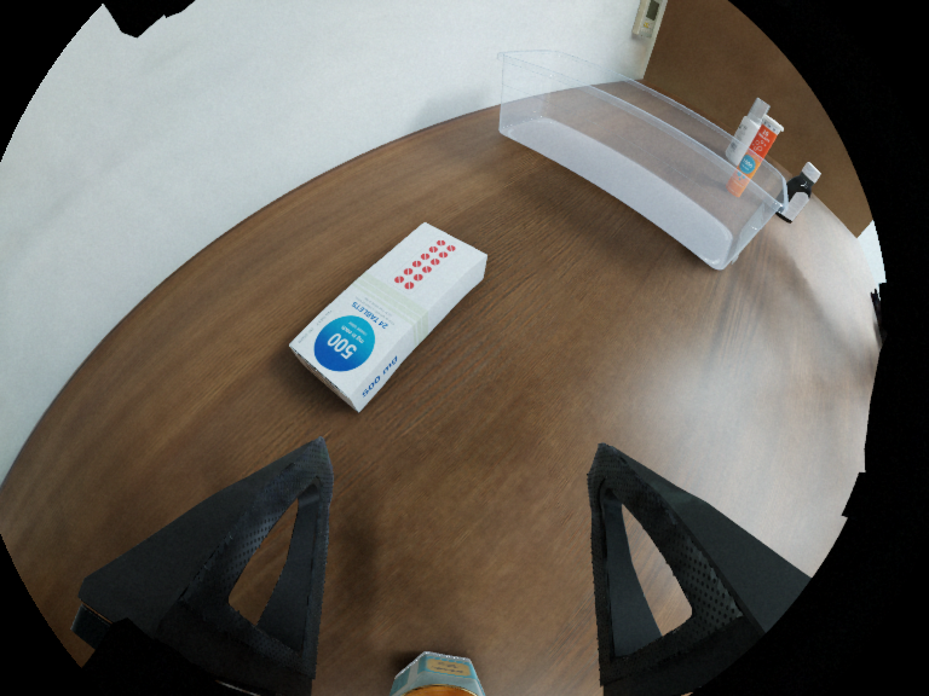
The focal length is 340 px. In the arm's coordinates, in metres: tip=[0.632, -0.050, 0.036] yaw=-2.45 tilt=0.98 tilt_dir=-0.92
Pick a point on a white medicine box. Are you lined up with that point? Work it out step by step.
White medicine box: at (398, 324)
Going straight down, the gripper lands at: (451, 488)
Error right in the image ≈ -0.032 m
Error up in the image ≈ 0.079 m
Image right, in the arm's axes = (cos(yaw), sin(yaw)) = (cos(-2.45), sin(-2.45)) = (-0.770, -0.638)
Image up, in the arm's axes = (-sin(yaw), cos(yaw)) = (0.638, -0.770)
Move = error right × image right + error up × image up = -0.032 × (-0.770, -0.638) + 0.079 × (0.638, -0.770) = (0.075, -0.040) m
New position = tip + move = (0.632, -0.050) + (0.075, -0.040) = (0.707, -0.090) m
Length of the move = √(0.075² + (-0.040)²) = 0.085 m
Lined up (within 0.02 m)? 0.085 ≥ 0.02, so no
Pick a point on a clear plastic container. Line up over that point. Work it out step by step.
Clear plastic container: at (678, 174)
Going straight down, the gripper lands at: (451, 488)
Error right in the image ≈ 0.181 m
Error up in the image ≈ 0.230 m
Image right, in the arm's axes = (cos(yaw), sin(yaw)) = (cos(-2.45), sin(-2.45)) = (-0.770, -0.638)
Image up, in the arm's axes = (-sin(yaw), cos(yaw)) = (0.638, -0.770)
Move = error right × image right + error up × image up = 0.181 × (-0.770, -0.638) + 0.230 × (0.638, -0.770) = (0.007, -0.293) m
New position = tip + move = (0.632, -0.050) + (0.007, -0.293) = (0.639, -0.343) m
Length of the move = √(0.007² + (-0.293)²) = 0.293 m
Already lined up (within 0.02 m)? 0.293 ≥ 0.02, so no
